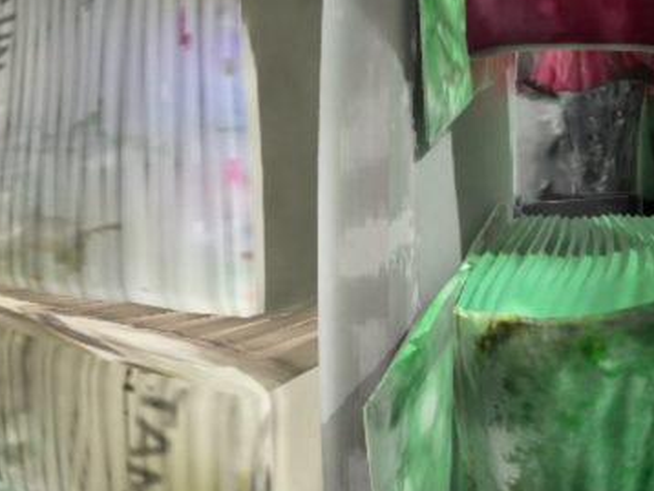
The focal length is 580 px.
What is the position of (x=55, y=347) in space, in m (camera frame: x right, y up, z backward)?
(-0.101, -0.038, -0.200)

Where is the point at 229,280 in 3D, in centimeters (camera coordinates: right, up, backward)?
(-2.9, -1.0, -17.1)

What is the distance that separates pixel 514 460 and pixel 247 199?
0.342ft

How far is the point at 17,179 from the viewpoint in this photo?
20.6 centimetres

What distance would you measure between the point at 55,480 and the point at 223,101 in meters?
0.16

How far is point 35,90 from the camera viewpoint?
20.2 cm

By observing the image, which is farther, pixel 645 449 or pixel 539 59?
pixel 539 59

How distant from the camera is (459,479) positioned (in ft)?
0.57

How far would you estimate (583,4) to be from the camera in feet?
0.50

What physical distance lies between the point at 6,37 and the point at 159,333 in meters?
0.14

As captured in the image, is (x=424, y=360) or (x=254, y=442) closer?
(x=424, y=360)

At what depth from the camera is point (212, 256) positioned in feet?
0.57

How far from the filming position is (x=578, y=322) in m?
0.13

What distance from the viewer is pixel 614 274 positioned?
15.5 centimetres

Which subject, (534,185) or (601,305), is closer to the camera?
(601,305)

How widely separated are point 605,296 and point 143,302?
141 mm

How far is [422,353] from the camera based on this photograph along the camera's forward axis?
0.415 feet
